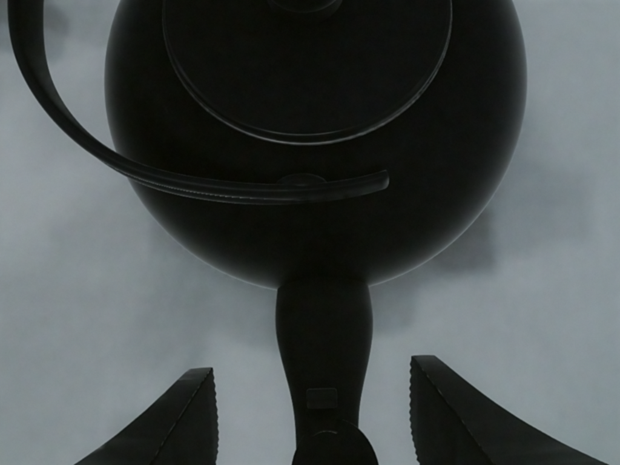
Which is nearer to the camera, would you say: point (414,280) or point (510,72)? point (510,72)
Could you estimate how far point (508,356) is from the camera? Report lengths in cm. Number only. 18.7
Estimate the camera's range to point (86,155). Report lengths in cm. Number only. 20.8
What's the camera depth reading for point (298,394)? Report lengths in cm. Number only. 11.7
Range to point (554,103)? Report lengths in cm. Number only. 20.8
